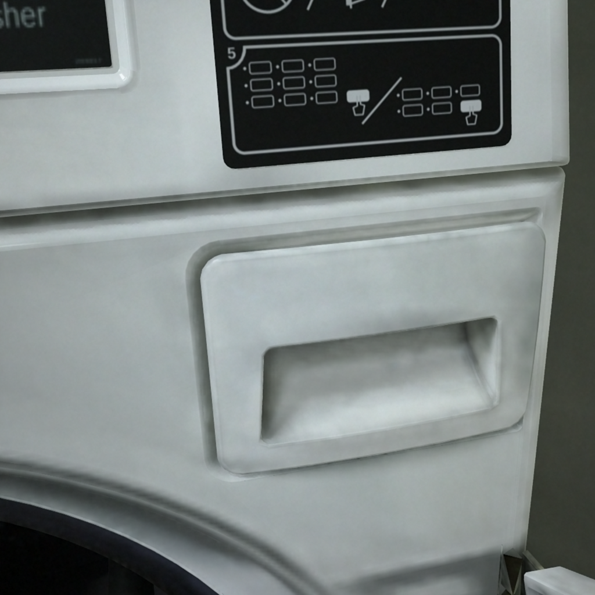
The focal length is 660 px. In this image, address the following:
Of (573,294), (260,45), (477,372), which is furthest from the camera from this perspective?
(573,294)

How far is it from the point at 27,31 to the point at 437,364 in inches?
8.16

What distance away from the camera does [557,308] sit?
1.593 ft

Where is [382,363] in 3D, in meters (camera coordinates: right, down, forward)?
(0.038, 0.029, 0.293)

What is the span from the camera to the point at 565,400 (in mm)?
490

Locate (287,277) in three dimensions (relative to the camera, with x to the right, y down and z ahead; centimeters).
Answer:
(-0.4, -0.7, 24.3)

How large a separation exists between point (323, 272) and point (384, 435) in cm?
8.0

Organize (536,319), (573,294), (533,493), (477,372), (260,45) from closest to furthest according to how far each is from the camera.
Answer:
(260,45) → (536,319) → (477,372) → (573,294) → (533,493)

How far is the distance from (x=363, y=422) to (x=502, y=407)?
0.209 ft

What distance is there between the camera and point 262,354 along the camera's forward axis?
252mm

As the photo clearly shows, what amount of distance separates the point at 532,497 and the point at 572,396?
0.385 ft

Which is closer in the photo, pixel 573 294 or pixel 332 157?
pixel 332 157

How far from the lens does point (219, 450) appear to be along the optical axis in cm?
26.7

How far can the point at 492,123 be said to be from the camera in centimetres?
24.8

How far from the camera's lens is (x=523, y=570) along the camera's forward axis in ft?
1.06

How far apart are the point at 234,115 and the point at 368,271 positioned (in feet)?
0.24

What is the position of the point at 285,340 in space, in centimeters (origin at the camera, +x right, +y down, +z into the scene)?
(-0.5, 1.6, 25.1)

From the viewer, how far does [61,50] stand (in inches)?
8.33

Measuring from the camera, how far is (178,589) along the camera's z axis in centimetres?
32.4

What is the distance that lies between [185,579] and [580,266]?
323 millimetres

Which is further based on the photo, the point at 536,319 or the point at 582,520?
the point at 582,520

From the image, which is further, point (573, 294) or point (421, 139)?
point (573, 294)

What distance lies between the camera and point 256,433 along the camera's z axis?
26.5 centimetres
